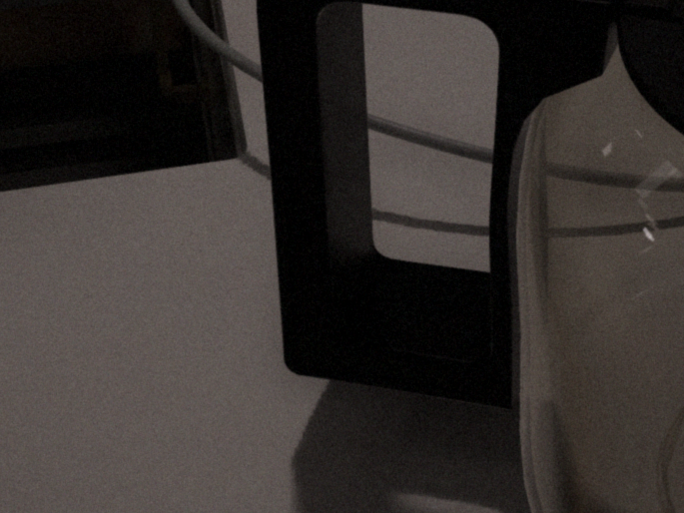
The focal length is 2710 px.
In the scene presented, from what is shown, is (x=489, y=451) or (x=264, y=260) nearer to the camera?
(x=489, y=451)

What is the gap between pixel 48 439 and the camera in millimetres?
491

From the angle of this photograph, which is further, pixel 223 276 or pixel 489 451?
pixel 223 276

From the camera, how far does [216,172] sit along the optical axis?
553mm

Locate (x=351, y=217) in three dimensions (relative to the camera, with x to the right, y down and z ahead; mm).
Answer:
(2, -7, 469)

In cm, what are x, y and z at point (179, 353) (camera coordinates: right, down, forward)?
(-3.1, 1.8, 50.7)

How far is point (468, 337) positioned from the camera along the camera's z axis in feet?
1.537

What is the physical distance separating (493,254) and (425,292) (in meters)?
0.035

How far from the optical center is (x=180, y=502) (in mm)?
475

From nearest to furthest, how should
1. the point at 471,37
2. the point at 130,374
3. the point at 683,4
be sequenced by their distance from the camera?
the point at 683,4, the point at 130,374, the point at 471,37

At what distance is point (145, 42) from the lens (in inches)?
88.17

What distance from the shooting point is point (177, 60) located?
2.233 meters

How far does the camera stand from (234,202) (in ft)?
1.785

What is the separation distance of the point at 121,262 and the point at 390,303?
75mm

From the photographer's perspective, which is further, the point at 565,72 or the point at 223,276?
the point at 223,276

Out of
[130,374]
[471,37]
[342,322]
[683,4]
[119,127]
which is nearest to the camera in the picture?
[683,4]

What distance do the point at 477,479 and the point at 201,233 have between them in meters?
0.092

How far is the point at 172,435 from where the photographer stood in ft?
1.605

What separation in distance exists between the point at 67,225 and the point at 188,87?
3.912 feet

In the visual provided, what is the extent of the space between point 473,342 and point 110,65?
5.866 feet

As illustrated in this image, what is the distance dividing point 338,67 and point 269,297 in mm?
83

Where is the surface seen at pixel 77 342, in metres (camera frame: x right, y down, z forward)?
(-0.050, 0.016, 0.512)

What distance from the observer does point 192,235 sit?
1.760 feet
